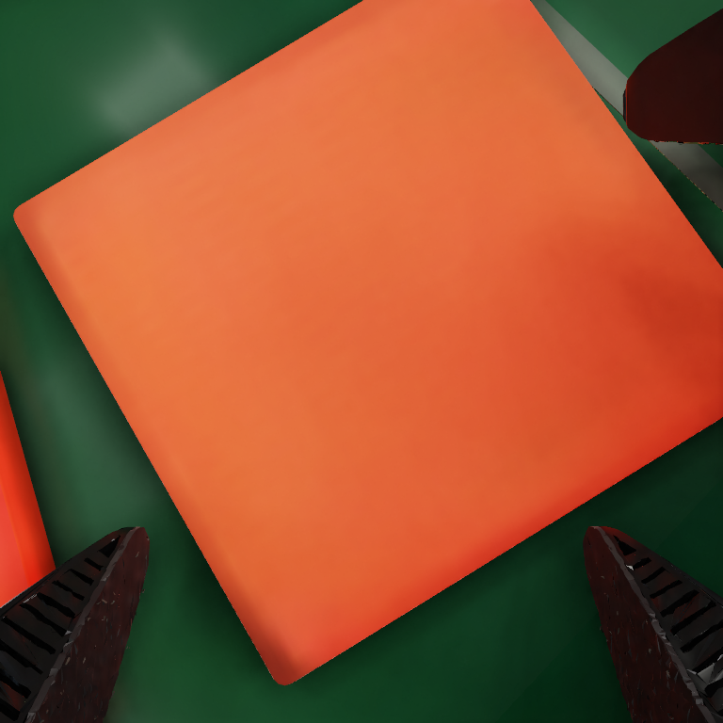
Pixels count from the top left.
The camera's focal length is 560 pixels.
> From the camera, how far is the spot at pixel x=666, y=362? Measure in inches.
Close to 5.1 in.
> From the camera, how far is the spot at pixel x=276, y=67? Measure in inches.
Close to 5.4 in.
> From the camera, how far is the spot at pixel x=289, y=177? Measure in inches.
Close to 5.3 in.
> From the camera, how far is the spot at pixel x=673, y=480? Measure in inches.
Close to 5.5 in.
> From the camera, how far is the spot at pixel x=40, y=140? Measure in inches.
Close to 5.9 in.
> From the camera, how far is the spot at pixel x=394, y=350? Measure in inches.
Close to 5.1 in.
